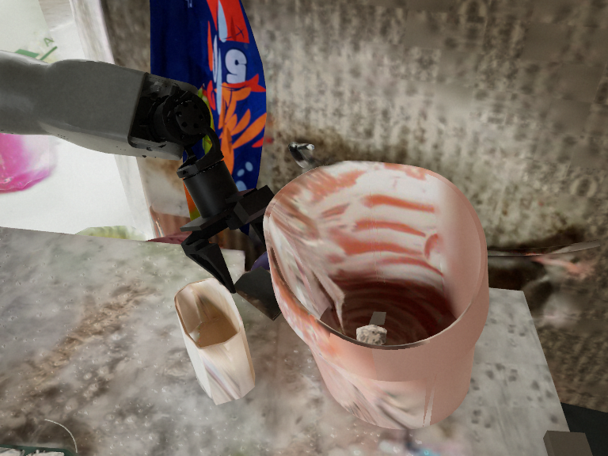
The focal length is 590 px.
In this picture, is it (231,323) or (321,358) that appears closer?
(321,358)

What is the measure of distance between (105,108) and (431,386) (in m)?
0.475

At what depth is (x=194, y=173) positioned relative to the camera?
71.5 cm

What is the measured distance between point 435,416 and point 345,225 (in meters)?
0.232

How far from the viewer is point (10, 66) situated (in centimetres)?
70.5

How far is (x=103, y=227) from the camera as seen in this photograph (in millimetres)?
1660

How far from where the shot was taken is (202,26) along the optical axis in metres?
1.075

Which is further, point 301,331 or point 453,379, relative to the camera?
point 453,379

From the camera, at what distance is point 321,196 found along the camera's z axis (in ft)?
2.168

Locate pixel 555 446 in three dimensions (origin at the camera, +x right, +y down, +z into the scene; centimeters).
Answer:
(25.3, 22.0, 59.3)

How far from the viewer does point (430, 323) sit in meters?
0.690

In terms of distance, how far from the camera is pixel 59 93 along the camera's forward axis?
0.693 m

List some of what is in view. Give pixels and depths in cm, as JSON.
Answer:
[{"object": "cream cup", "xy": [221, 332], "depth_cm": 70.0}]

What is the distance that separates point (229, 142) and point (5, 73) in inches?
21.67

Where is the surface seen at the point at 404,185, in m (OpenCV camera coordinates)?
(0.113, -0.048, 0.664)

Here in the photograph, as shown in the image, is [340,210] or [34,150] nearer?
[340,210]

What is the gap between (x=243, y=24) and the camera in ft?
3.502

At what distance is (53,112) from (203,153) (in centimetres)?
54.9
